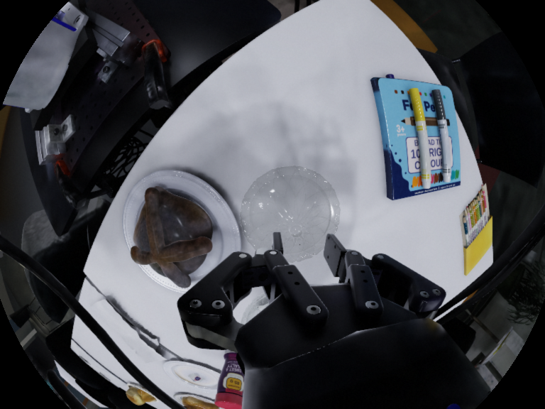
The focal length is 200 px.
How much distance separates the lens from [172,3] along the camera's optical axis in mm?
163

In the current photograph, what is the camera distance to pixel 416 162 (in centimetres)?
21.7

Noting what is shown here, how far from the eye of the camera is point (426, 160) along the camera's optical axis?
20.3 centimetres

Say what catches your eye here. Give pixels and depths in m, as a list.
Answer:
- yellow marker (425, 175): 0.210 m
- dark brown bread (178, 229): 0.220 m
- white sheet (103, 306): 0.284 m
- white plate (182, 372): 0.348 m

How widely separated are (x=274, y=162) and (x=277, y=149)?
17 mm

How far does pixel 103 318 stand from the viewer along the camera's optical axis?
303 mm

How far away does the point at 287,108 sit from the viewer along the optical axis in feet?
0.723

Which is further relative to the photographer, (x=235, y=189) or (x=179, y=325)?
(x=179, y=325)

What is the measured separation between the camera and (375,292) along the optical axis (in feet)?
0.248

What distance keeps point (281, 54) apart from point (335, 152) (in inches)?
5.74

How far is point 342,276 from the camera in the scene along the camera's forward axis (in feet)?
0.412

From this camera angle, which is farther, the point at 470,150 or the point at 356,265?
the point at 470,150

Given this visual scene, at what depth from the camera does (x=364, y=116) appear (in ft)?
0.729

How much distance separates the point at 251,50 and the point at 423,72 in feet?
0.879

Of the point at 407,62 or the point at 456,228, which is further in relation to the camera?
the point at 456,228

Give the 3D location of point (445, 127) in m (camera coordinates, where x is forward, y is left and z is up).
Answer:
(0.191, -0.246, 0.109)

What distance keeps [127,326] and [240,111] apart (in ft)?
1.561

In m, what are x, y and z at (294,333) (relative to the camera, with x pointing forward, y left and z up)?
(0.062, -0.008, -0.047)
